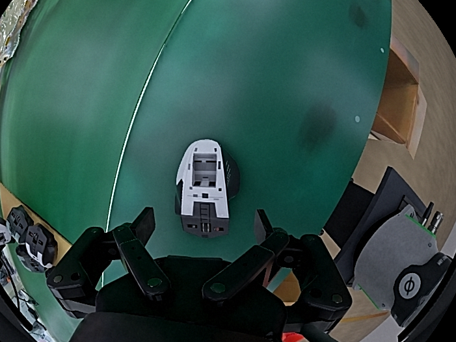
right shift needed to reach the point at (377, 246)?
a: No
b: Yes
b
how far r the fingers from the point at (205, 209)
1.7 cm
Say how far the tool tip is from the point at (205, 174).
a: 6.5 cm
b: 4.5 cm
b
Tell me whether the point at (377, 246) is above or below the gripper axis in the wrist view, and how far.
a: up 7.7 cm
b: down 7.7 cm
b
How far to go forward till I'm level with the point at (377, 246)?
1.1 cm
